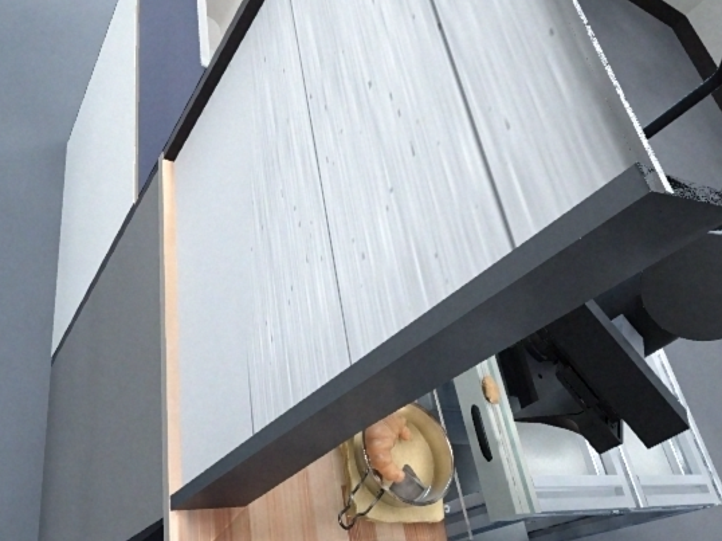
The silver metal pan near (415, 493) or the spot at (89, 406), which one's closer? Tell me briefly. The silver metal pan near (415, 493) is closer.
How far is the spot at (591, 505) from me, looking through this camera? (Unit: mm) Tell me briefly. The spot at (591, 505) sits about 721 millimetres away.
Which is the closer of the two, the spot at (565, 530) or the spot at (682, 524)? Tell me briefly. Going with the spot at (565, 530).
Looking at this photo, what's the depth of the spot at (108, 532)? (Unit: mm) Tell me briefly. Depth: 556 millimetres.
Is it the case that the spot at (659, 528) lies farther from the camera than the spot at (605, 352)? Yep.
